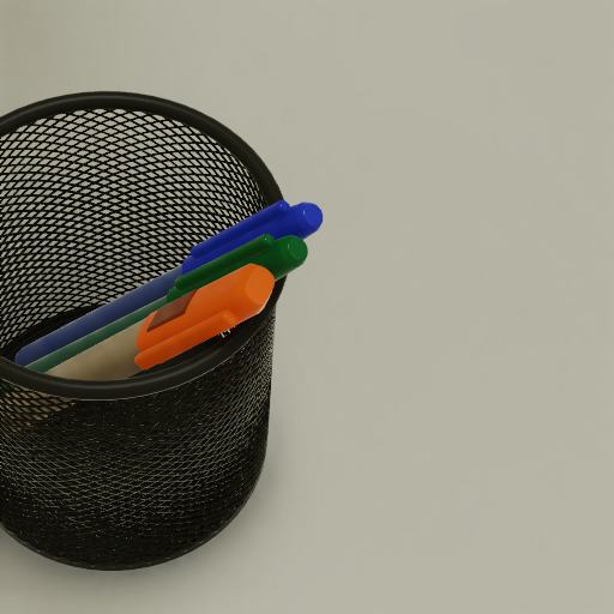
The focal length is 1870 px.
- depth to the black mesh pen holder at (119, 499): 468 millimetres
- Euclidean distance the highlighter at (182, 335) to the black mesh pen holder at (119, 499): 58 millimetres
- viewer distance to pixel (30, 349): 521 millimetres
- lens-to-pixel (32, 467) distance: 461 millimetres
- farther one between pixel (1, 524) and the highlighter at (182, 335): pixel (1, 524)
